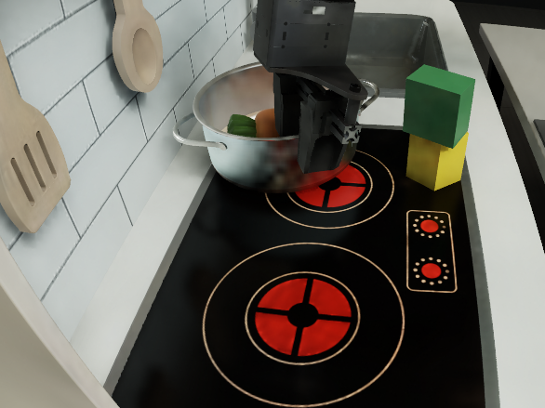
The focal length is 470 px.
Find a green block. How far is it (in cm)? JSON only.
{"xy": [431, 111], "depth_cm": 27.8}
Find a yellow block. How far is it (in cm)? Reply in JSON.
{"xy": [435, 176], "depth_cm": 30.5}
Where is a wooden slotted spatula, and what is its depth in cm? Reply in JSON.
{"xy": [18, 128], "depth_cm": 16.3}
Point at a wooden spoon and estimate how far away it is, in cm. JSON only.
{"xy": [146, 55], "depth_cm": 27.0}
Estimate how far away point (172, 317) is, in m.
0.24
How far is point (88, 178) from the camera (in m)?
0.25
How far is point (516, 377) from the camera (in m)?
0.20
